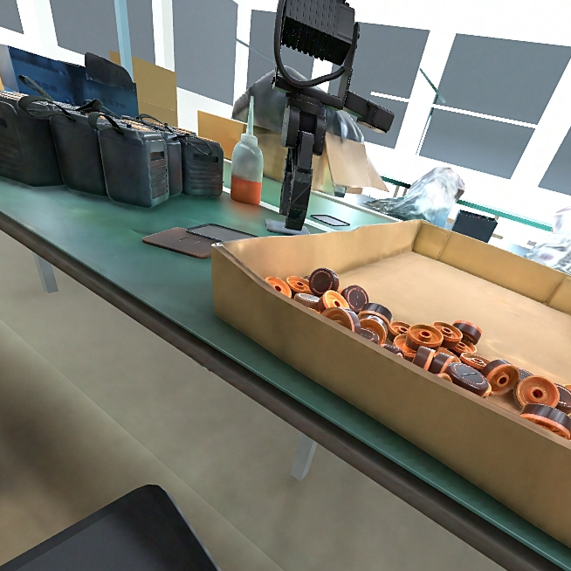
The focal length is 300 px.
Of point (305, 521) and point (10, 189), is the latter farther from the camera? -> no
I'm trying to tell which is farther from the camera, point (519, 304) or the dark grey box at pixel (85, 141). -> the dark grey box at pixel (85, 141)
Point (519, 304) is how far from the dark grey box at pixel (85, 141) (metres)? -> 0.627 m
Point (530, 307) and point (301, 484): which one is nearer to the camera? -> point (530, 307)
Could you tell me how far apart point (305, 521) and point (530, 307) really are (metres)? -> 0.761 m
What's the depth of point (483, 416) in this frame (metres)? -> 0.112 m
